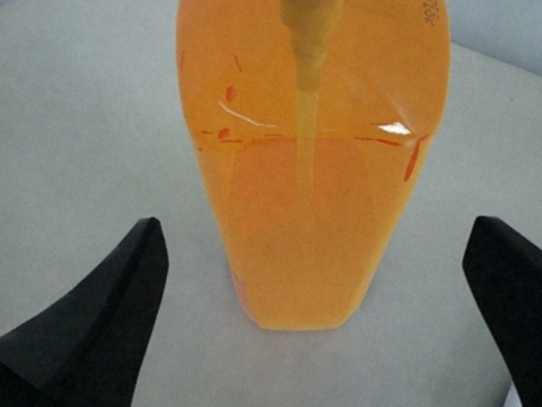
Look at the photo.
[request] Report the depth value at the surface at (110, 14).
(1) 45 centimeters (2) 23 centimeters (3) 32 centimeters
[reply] (1) 45 centimeters
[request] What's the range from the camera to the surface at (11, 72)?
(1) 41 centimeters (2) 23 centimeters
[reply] (1) 41 centimeters
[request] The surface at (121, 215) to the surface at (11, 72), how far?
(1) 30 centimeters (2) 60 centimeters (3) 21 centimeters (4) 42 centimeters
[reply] (3) 21 centimeters
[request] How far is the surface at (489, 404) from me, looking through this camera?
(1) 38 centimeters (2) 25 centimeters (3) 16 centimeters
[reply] (2) 25 centimeters
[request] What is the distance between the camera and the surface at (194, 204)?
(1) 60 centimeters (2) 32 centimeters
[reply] (2) 32 centimeters
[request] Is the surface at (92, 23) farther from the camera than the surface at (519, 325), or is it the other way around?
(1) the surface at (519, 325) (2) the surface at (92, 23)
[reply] (2) the surface at (92, 23)
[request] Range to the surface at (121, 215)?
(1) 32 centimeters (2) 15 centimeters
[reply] (1) 32 centimeters
